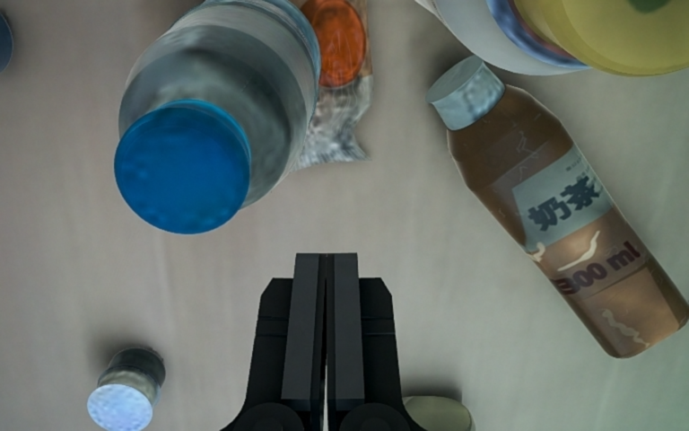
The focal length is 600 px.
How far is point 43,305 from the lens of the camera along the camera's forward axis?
0.36 meters

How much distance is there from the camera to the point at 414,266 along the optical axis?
1.170 feet

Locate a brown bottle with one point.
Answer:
(612,296)

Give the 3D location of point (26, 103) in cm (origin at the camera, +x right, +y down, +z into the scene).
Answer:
(-16.4, -5.8, 31.1)

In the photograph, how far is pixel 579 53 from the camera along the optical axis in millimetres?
106

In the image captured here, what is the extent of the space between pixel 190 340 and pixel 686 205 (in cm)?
30.4

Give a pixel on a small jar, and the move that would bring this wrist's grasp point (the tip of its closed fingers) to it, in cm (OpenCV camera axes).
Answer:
[141,391], offset (-11.4, 8.2, 21.5)

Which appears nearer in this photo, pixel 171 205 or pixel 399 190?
pixel 171 205

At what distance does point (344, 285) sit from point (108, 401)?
28.0 cm

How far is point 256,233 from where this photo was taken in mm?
346

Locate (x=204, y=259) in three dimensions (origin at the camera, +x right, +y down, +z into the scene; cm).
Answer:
(-8.2, 2.6, 35.3)

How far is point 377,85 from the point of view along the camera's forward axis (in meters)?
0.31

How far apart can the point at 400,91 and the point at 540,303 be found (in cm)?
15.9

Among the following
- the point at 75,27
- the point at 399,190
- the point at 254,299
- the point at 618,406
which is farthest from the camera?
the point at 618,406

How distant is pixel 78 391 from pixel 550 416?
1.028ft

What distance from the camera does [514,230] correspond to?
11.49 inches

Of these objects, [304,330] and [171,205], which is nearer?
[304,330]

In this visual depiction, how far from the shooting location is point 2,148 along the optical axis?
12.66 inches

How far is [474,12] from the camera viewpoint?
138mm
